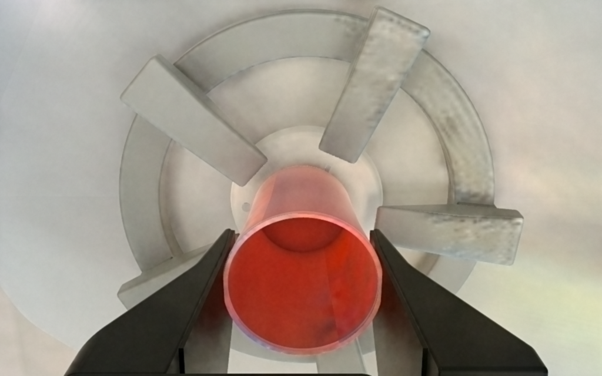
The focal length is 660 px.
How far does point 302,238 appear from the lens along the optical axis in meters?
0.225

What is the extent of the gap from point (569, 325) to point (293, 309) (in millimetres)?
123

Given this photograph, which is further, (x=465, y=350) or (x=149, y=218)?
(x=149, y=218)

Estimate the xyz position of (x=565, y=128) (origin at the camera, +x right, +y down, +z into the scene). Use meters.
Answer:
(0.092, -0.021, 0.228)

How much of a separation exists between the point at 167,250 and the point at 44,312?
0.198 feet

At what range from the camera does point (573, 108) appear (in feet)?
0.742

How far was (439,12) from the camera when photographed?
0.705ft

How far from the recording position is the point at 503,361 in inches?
4.86

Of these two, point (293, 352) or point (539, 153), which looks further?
point (539, 153)

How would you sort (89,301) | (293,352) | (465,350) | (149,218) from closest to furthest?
(465,350) → (293,352) → (149,218) → (89,301)

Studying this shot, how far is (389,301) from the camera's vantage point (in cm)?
16.2

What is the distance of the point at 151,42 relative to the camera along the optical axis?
218mm

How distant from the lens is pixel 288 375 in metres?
0.119

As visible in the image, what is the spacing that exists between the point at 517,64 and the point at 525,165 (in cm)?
3.6

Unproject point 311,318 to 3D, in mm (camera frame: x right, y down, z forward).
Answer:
(3, 38, 193)

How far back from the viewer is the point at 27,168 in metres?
0.233

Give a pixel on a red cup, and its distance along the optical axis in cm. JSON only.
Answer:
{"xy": [288, 249], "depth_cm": 22.6}

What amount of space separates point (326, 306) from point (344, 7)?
3.79 inches
